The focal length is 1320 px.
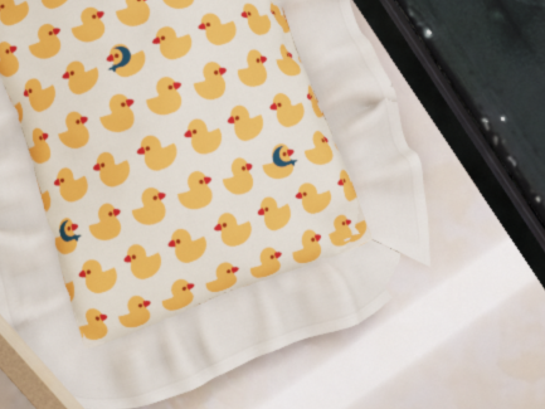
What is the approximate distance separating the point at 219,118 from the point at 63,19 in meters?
0.09

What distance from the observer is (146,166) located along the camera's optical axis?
1.997ft

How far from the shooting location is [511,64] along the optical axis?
2.203 feet

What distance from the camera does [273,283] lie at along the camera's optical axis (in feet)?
2.11

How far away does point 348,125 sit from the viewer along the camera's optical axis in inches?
25.50

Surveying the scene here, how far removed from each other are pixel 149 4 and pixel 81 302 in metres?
0.14

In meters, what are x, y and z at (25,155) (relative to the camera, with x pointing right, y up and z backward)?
(-0.118, 0.023, -0.632)

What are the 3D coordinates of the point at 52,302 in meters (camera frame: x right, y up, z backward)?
(-0.104, -0.046, -0.624)

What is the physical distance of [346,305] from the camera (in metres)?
0.63

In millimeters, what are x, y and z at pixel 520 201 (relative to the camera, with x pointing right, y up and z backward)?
(126, 1, -676)

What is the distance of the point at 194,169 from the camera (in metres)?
0.61

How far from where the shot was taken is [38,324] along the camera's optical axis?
62.6cm

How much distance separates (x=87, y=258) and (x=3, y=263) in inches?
1.58

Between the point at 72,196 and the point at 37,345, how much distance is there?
0.237 ft

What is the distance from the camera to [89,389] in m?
0.63

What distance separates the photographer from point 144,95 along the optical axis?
607mm
